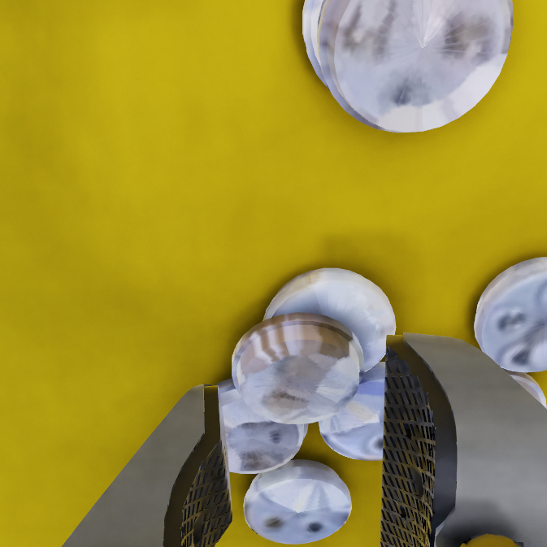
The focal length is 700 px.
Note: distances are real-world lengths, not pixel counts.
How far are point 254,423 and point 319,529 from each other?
0.041m

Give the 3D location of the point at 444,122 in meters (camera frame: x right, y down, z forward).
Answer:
(0.024, -0.021, 0.098)

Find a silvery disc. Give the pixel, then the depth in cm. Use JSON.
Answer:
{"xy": [275, 384], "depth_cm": 13.3}

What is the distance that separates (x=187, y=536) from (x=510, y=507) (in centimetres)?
4.7

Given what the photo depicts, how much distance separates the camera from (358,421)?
14.9cm

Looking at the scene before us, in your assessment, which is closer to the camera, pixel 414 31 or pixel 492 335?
pixel 414 31

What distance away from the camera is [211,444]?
0.108 meters

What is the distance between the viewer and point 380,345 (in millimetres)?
137

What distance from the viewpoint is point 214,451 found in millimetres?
108

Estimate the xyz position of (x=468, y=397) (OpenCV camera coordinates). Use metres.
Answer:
(0.024, 0.015, 0.087)

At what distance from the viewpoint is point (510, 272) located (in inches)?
5.34

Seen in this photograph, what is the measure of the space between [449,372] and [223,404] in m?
0.065

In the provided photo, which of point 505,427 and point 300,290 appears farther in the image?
point 300,290

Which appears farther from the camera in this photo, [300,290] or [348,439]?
[348,439]

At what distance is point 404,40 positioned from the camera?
0.301 ft

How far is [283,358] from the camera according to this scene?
0.422 feet

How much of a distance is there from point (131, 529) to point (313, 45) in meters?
0.073

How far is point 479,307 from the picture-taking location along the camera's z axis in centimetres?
13.7
